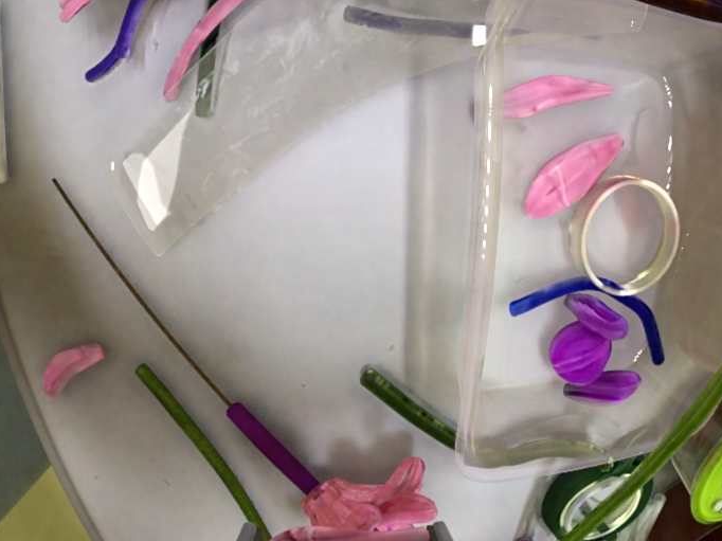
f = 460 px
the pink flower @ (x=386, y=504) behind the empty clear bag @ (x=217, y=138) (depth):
1 in.
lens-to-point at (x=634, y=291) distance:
7 in.
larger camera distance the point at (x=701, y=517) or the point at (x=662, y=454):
The point at (x=701, y=517).
